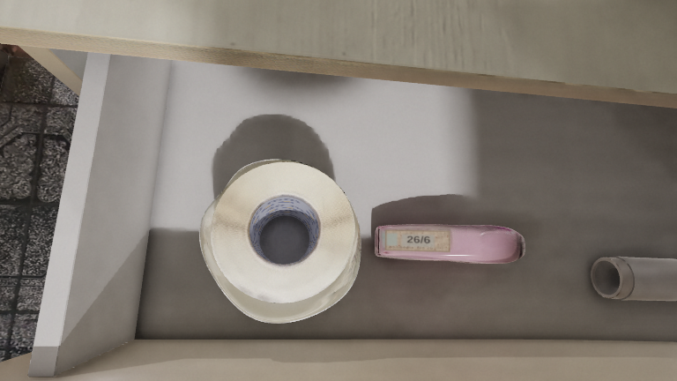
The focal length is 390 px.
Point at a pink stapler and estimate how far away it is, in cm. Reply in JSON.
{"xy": [429, 242], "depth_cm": 27.8}
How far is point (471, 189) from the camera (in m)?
0.335
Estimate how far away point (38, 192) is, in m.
1.154
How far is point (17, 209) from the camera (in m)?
1.139
